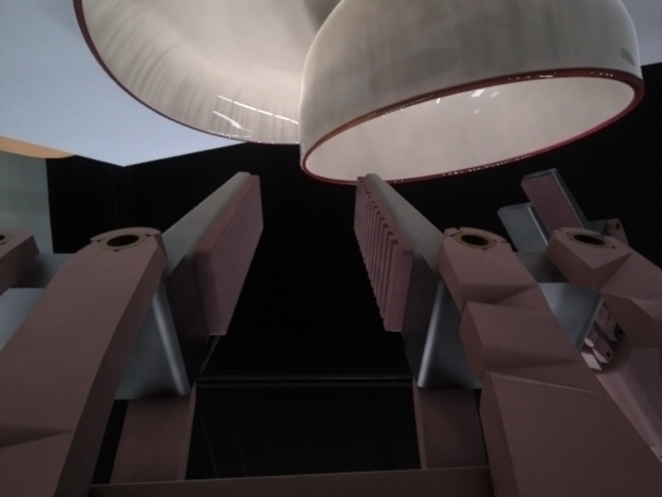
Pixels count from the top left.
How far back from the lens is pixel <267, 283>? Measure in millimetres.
1208 millimetres.
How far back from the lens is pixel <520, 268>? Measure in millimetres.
40 millimetres.
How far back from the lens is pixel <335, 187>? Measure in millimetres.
1167 millimetres.
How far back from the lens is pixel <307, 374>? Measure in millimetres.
966 millimetres.
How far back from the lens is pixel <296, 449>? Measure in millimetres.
1161 millimetres.
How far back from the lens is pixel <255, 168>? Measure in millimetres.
1283 millimetres.
